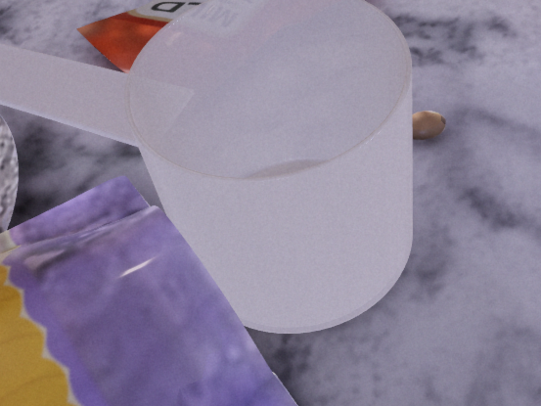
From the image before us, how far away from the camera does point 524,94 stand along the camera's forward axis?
0.21m

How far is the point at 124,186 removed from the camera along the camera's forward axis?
18.6 cm

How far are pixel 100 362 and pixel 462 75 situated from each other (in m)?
0.11

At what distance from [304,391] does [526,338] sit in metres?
0.04

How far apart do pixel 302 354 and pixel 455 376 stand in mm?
29

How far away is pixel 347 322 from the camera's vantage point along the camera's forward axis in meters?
0.17

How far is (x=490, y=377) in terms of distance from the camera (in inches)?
6.38

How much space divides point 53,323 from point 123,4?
0.393ft

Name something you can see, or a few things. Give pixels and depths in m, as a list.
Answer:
- white plastic scoop [323,98]: 0.185 m

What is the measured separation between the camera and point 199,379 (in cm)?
14.7

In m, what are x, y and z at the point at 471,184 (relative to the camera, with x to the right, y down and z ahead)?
(0.043, -0.004, 0.191)

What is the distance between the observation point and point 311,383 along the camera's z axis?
6.56 inches

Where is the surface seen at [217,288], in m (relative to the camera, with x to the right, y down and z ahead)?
(-0.009, 0.014, 0.150)

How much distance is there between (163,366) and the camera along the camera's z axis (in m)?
0.15

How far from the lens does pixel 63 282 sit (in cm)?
15.4
